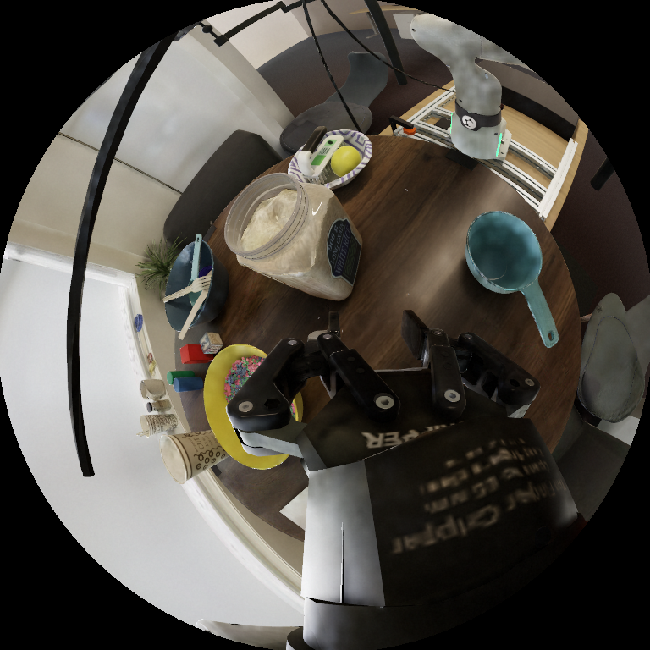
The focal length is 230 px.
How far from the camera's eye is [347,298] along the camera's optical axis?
0.300 meters

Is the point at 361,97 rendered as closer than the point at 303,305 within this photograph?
No

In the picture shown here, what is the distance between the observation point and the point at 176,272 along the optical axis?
15.88 inches

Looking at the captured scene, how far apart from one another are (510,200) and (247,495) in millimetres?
677

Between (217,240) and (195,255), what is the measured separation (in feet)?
0.297

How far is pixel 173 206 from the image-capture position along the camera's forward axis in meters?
1.253

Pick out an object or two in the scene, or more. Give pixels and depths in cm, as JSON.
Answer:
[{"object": "large teal measuring cup", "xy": [497, 241], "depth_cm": 21.4}, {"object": "large jar", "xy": [310, 206], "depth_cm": 18.1}]

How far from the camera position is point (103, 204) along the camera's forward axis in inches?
32.31

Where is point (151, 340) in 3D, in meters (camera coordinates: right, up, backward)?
(-0.877, -0.079, -0.908)

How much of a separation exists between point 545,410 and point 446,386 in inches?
10.56

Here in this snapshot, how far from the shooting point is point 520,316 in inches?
8.04

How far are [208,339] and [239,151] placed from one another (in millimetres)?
1335

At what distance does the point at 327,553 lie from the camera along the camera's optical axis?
0.030m

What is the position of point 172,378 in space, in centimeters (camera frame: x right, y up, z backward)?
(-30.1, -10.6, -36.8)

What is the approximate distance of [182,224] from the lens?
3.916ft

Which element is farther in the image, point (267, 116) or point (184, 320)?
point (267, 116)

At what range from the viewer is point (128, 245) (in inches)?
45.96

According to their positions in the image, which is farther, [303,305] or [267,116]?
[267,116]
